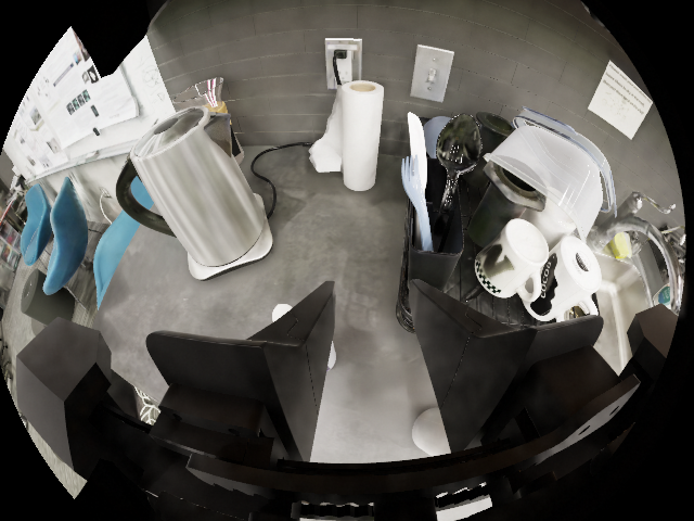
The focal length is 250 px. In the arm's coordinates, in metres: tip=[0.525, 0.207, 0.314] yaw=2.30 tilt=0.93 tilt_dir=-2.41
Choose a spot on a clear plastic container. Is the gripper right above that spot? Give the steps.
Clear plastic container: pixel (539, 147)
Where the gripper would land: (357, 359)
Gap right in the image ≈ 0.227 m
Gap up in the image ≈ 0.188 m
Image right, in the arm's axes = (cos(yaw), sin(yaw)) = (cos(2.30), sin(2.30)) = (-0.666, 0.746)
Image up, in the arm's axes = (-sin(yaw), cos(yaw)) = (-0.746, -0.666)
Move = gap right · image right + gap up · image up = 0.227 · (-0.666, 0.746) + 0.188 · (-0.746, -0.666) = (-0.291, 0.044) m
New position = tip + move = (0.525, 0.207) + (-0.291, 0.044) = (0.234, 0.251) m
Length of the move = √((-0.291)² + 0.044²) = 0.294 m
Lined up (within 0.02 m)? 0.294 ≥ 0.02, so no
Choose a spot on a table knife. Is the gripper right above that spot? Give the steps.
Table knife: pixel (418, 140)
Where the gripper would land: (357, 359)
Gap right in the image ≈ 0.068 m
Gap up in the image ≈ 0.196 m
Image right, in the arm's axes = (cos(yaw), sin(yaw)) = (cos(2.30), sin(2.30)) = (-0.666, 0.746)
Image up, in the arm's axes = (-sin(yaw), cos(yaw)) = (-0.746, -0.666)
Move = gap right · image right + gap up · image up = 0.068 · (-0.666, 0.746) + 0.196 · (-0.746, -0.666) = (-0.192, -0.080) m
New position = tip + move = (0.525, 0.207) + (-0.192, -0.080) = (0.333, 0.127) m
Length of the move = √((-0.192)² + (-0.080)²) = 0.208 m
Lined up (within 0.02 m)? 0.208 ≥ 0.02, so no
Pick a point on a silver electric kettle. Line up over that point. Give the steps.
Silver electric kettle: pixel (189, 190)
Where the gripper would land: (357, 359)
Gap right in the image ≈ -0.202 m
Gap up in the image ≈ 0.155 m
Image right, in the arm's axes = (cos(yaw), sin(yaw)) = (cos(2.30), sin(2.30)) = (-0.666, 0.746)
Image up, in the arm's axes = (-sin(yaw), cos(yaw)) = (-0.746, -0.666)
Move = gap right · image right + gap up · image up = -0.202 · (-0.666, 0.746) + 0.155 · (-0.746, -0.666) = (0.019, -0.254) m
New position = tip + move = (0.525, 0.207) + (0.019, -0.254) = (0.544, -0.047) m
Length of the move = √(0.019² + (-0.254)²) = 0.255 m
Lined up to begin with (within 0.02 m)? 0.255 ≥ 0.02, so no
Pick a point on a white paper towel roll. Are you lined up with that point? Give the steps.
White paper towel roll: pixel (357, 124)
Where the gripper would land: (357, 359)
Gap right in the image ≈ 0.005 m
Gap up in the image ≈ 0.315 m
Image right, in the arm's axes = (cos(yaw), sin(yaw)) = (cos(2.30), sin(2.30)) = (-0.666, 0.746)
Image up, in the arm's axes = (-sin(yaw), cos(yaw)) = (-0.746, -0.666)
Move = gap right · image right + gap up · image up = 0.005 · (-0.666, 0.746) + 0.315 · (-0.746, -0.666) = (-0.238, -0.206) m
New position = tip + move = (0.525, 0.207) + (-0.238, -0.206) = (0.287, 0.001) m
Length of the move = √((-0.238)² + (-0.206)²) = 0.315 m
Lined up (within 0.02 m)? 0.315 ≥ 0.02, so no
